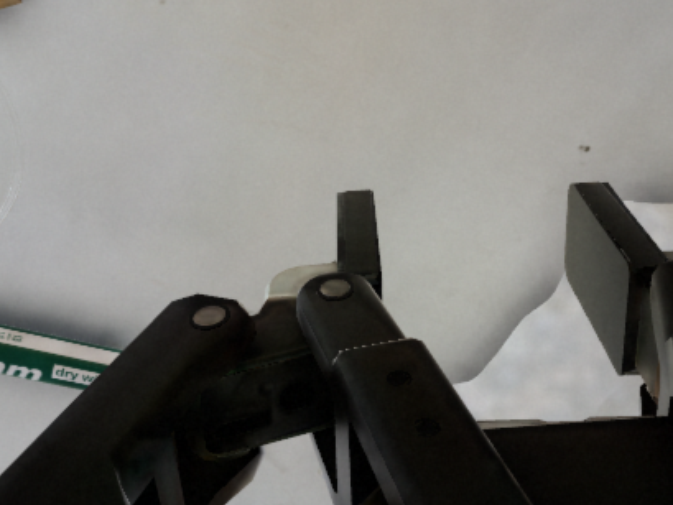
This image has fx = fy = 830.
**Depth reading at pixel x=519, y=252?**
Pixel x=519, y=252 is at a depth of 28.0 centimetres.

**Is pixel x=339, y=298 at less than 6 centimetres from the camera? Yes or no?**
No.

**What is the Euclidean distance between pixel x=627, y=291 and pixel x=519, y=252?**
The distance of pixel x=627, y=291 from pixel x=519, y=252 is about 14.7 centimetres.

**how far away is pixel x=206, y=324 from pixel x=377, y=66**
The distance of pixel x=377, y=66 from pixel x=206, y=324 is about 14.6 centimetres.

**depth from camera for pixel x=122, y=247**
The z-distance from the camera to pixel x=122, y=247 is 27.9 centimetres.

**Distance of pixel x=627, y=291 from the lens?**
The estimated depth of pixel x=627, y=291 from the camera is 13.4 centimetres.

